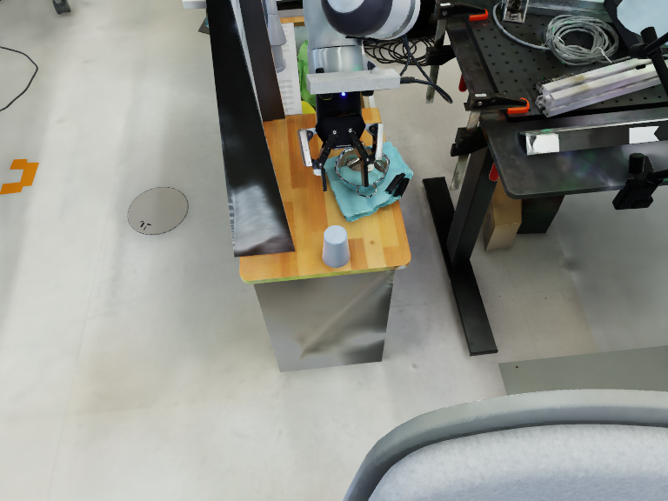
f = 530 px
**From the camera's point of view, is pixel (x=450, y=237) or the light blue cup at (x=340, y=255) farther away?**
pixel (x=450, y=237)

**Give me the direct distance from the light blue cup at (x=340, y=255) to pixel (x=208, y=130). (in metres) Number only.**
1.20

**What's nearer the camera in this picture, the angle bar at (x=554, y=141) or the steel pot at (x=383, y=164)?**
angle bar

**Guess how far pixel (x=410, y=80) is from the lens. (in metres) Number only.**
0.78

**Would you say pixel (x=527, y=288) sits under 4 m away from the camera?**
Yes

